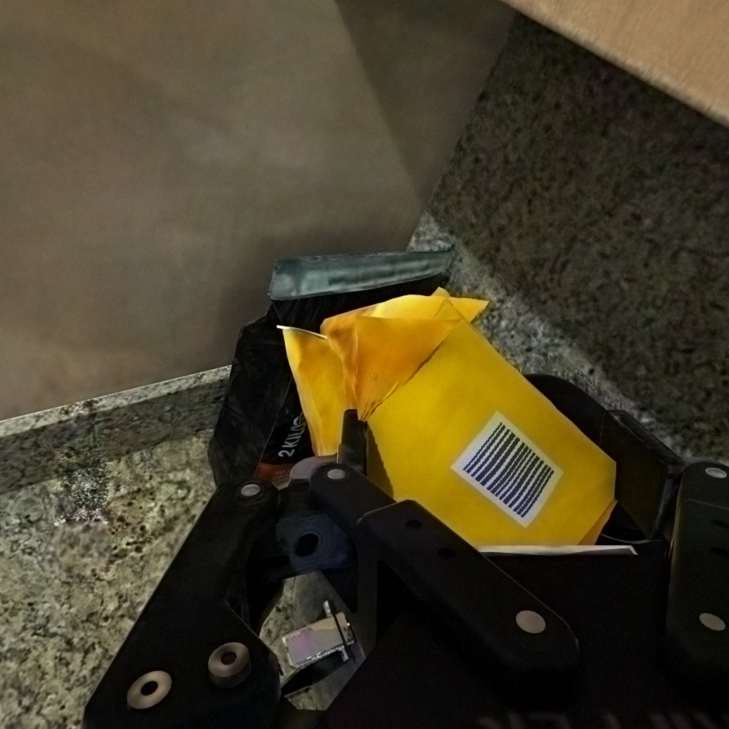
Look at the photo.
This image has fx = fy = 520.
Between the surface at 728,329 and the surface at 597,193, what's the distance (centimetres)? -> 18.1
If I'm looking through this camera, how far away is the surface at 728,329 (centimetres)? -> 47.2
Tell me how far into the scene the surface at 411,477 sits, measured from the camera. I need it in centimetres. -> 14.4
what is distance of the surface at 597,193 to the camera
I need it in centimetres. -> 53.2
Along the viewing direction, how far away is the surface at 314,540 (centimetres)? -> 11.4
